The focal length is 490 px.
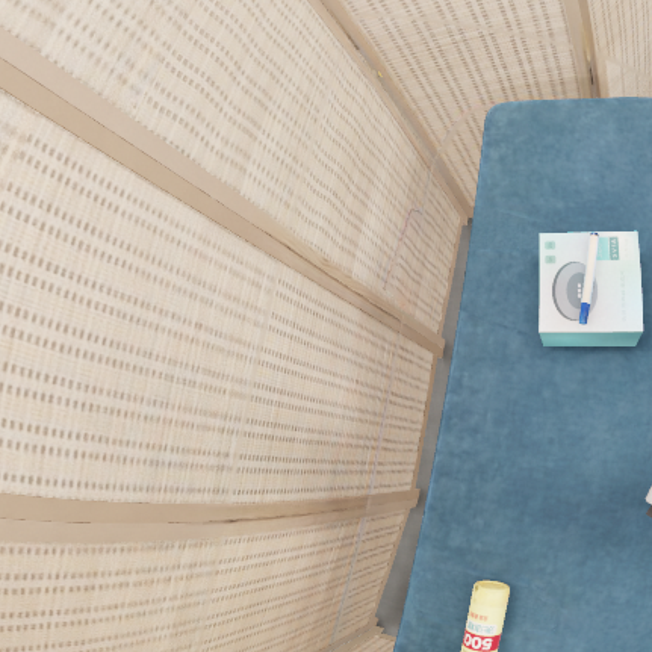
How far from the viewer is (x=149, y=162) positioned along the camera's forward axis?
60.2 centimetres

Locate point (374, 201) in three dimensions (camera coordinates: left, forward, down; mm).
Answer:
(-113, 1127, -294)

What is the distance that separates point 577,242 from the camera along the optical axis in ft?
2.215

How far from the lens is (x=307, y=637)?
1.105m

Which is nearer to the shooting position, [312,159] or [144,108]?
[144,108]

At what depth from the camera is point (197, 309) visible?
2.324 feet

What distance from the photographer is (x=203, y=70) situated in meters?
0.650

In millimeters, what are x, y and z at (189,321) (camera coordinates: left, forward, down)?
(199, 697, -5)

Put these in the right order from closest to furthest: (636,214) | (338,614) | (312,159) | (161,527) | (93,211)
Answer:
1. (93,211)
2. (161,527)
3. (636,214)
4. (312,159)
5. (338,614)

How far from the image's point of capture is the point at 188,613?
0.733 metres

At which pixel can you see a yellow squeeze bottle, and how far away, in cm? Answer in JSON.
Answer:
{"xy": [487, 642], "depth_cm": 62.6}

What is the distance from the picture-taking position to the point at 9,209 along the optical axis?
0.449 metres

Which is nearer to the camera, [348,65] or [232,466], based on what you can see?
[232,466]

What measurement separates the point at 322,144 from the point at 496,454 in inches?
26.33

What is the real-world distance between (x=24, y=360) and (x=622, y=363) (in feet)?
2.762

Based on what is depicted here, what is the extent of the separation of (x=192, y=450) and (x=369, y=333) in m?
0.582

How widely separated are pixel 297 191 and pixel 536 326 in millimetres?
494

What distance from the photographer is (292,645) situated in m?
1.049
